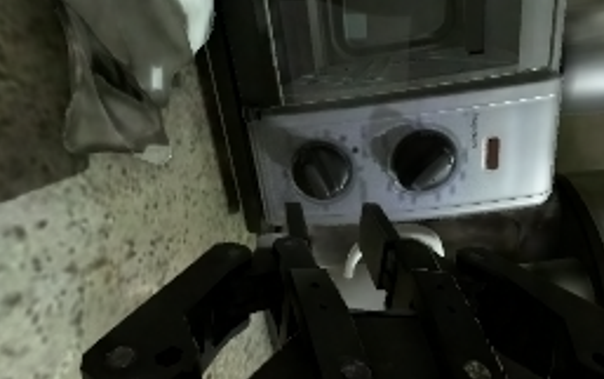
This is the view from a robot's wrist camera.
What is the distance between the camera and pixel [386, 326]? (Unit: centimeters) No need to be exact.
Measured from the camera, pixel [386, 326] is 10cm away.
What is the distance between the camera and pixel [71, 363]? (Unit: centimeters) No need to be exact.
Measured from the camera, pixel [71, 363] is 15cm away.
What is the distance between the camera and pixel [45, 351]? (Unit: centimeters) No need to be exact.
Measured from the camera, pixel [45, 351] is 14cm away.
What is the distance between the camera and pixel [290, 368]? (Unit: centimeters) No need to be exact.
Measured from the camera, pixel [290, 368] is 8cm away.
What is the distance between the camera and pixel [59, 255]? (Unit: centimeters) No need to be exact.
Measured from the camera, pixel [59, 255] is 14cm away.
What is the distance between the camera and pixel [177, 67]? (Unit: centimeters) No need to be exact.
Measured from the camera, pixel [177, 67] is 17cm away.
